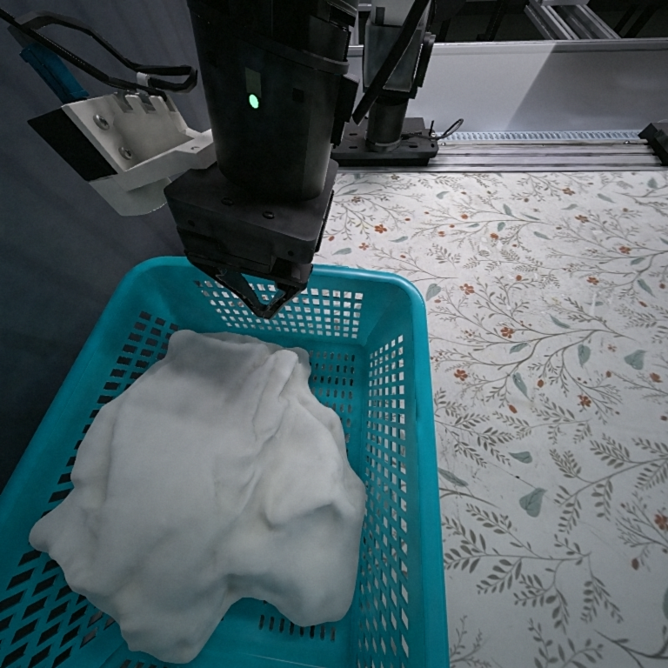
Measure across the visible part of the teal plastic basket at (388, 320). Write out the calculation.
Real size: about 26.4 cm
Edges: (19, 462), (437, 462)
Size in pixels = 437 - 19 = 418 px
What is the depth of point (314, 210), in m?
0.104
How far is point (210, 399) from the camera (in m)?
0.163
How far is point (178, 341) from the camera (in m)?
0.195
